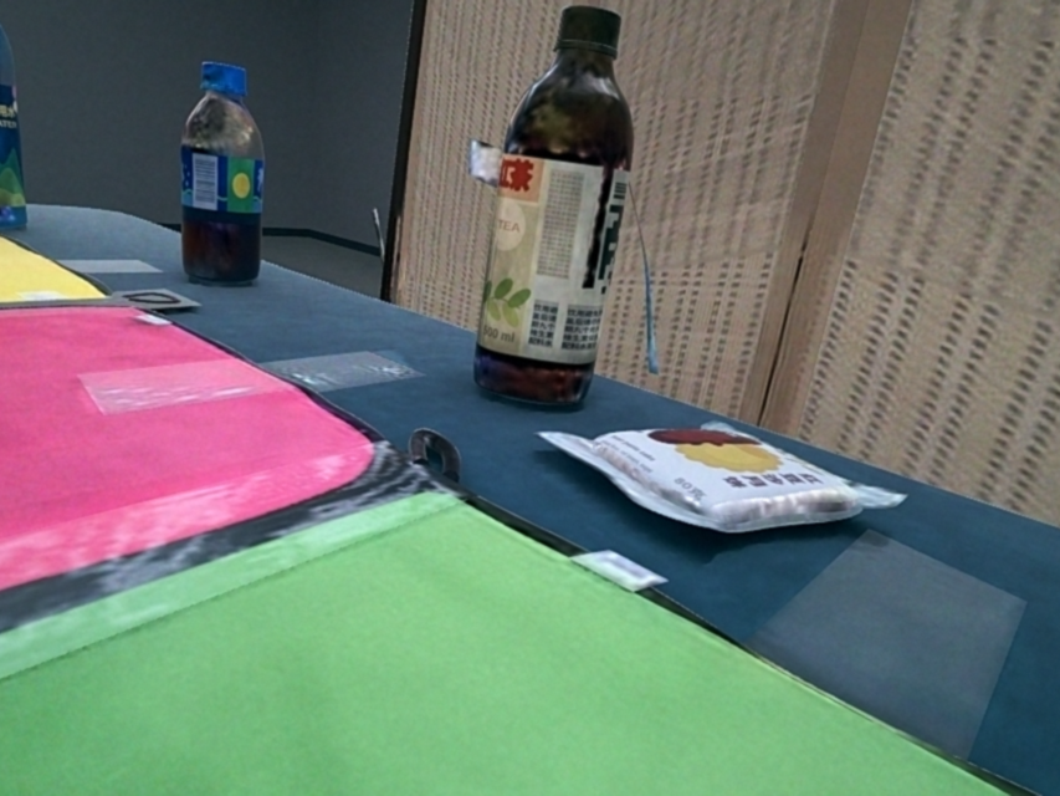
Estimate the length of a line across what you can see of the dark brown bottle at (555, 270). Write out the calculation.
Physical span ≈ 15.7 cm
Opposite edges: (538, 79), (568, 404)
Span in pixels = √((568 - 538)² + (404 - 79)²) = 326 px
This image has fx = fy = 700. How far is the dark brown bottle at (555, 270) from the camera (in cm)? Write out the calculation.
Distance from the camera = focal length · physical span / span in pixels = 700 · 15.7 / 326 = 33.7 cm
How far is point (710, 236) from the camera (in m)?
0.834
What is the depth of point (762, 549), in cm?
24.8
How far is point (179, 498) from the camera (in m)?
0.218
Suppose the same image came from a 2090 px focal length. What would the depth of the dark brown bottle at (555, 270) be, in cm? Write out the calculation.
Distance from the camera = focal length · physical span / span in pixels = 2090 · 15.7 / 326 = 100.7 cm
